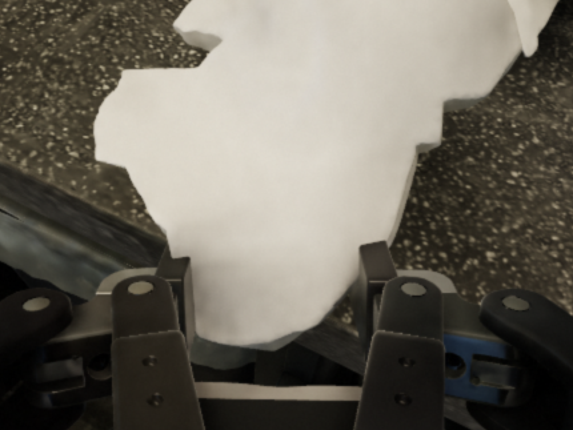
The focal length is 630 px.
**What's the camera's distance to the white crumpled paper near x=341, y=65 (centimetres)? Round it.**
14 cm

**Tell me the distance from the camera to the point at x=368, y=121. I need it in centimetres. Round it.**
15 cm

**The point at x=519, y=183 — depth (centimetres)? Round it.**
26 cm

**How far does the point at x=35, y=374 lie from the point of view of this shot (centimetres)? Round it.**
12 cm

